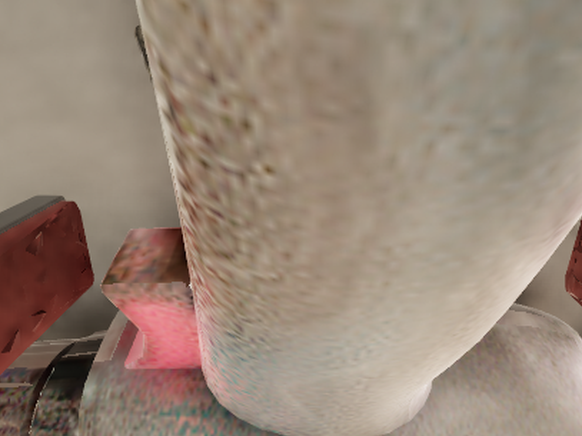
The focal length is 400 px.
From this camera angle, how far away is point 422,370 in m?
0.060

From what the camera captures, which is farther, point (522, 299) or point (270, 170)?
point (522, 299)

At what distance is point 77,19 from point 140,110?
1.9 centimetres

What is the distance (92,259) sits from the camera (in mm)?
123

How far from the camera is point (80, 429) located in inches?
3.53

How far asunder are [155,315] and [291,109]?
0.192ft

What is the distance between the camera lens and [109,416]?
0.086 m

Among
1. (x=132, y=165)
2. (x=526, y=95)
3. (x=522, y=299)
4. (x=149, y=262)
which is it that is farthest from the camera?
(x=522, y=299)

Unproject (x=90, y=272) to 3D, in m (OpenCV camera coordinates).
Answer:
(-0.036, 0.010, 0.077)

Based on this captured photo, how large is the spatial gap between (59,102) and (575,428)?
0.129 meters

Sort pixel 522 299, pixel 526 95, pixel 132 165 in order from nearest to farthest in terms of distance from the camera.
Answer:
pixel 526 95, pixel 132 165, pixel 522 299

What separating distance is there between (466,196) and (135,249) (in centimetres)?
6.1

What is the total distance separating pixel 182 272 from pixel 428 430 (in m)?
0.060

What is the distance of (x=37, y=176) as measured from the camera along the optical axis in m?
0.101

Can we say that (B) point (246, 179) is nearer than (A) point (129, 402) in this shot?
Yes

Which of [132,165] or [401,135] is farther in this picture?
[132,165]

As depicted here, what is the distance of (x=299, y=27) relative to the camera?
2.2cm

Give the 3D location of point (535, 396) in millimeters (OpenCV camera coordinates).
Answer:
(55, 40, 87)

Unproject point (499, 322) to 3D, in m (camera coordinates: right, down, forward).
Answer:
(0.054, 0.027, 0.100)

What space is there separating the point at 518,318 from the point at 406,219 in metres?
0.091

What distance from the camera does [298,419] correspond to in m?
0.075

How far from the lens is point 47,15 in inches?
2.88

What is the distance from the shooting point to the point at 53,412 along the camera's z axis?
10.8cm
